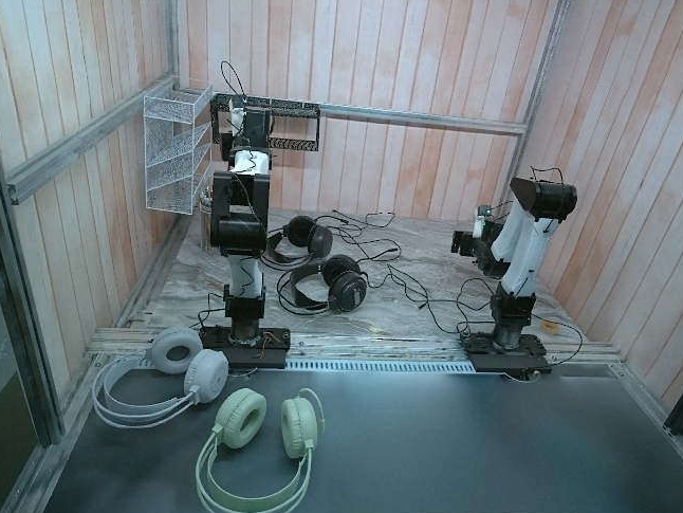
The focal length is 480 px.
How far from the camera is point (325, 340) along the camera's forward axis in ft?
3.696

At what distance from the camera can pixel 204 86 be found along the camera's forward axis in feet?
5.136

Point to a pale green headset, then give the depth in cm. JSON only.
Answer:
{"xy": [238, 411], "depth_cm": 79.6}

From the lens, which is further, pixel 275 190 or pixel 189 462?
pixel 275 190

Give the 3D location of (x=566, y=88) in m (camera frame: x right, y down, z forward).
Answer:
(0.714, -0.533, 1.518)

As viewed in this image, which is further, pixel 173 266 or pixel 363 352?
pixel 173 266

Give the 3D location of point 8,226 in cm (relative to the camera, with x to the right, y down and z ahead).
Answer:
(-43.9, -3.9, 64.5)

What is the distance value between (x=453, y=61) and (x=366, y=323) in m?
0.962

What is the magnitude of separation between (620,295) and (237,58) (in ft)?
4.317

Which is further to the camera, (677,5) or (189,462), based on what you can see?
(677,5)

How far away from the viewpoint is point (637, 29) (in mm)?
1236

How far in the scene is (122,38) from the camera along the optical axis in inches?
44.95

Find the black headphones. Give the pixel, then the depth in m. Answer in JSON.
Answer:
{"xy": [351, 291], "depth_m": 1.182}

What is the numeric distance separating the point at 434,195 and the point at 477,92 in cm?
39.1

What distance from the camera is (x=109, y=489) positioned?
75.4 centimetres

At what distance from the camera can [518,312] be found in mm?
1100

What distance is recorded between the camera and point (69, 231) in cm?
91.5

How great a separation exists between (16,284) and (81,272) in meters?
0.333

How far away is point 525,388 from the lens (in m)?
1.054
